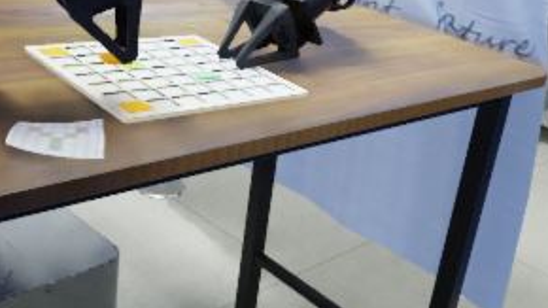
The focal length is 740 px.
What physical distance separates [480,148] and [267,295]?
2.636 ft

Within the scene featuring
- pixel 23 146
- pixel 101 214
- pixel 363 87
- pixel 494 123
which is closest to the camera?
pixel 23 146

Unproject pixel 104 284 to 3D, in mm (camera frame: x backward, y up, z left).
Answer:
(-1396, -240, 311)

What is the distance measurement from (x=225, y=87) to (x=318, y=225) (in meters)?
1.334

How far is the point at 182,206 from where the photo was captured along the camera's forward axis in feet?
6.914

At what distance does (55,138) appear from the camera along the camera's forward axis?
2.088 feet

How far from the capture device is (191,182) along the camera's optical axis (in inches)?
88.81

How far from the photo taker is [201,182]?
2.263 meters

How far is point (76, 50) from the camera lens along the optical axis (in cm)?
86.2

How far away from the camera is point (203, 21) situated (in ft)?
3.511

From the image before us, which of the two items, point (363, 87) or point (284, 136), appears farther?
point (363, 87)

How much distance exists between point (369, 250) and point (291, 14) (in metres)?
1.217

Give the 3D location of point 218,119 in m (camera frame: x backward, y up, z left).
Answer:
(-0.726, 0.033, 0.054)

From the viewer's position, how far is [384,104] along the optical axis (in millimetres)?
834

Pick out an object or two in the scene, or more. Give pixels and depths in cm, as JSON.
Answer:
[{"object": "pattern card", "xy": [50, 140], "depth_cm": 63.1}, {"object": "white grid board", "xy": [174, 95], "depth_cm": 75.7}]

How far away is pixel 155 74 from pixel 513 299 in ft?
4.473

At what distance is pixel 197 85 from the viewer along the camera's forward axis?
0.802 m

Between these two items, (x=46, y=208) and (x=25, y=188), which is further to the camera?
(x=46, y=208)
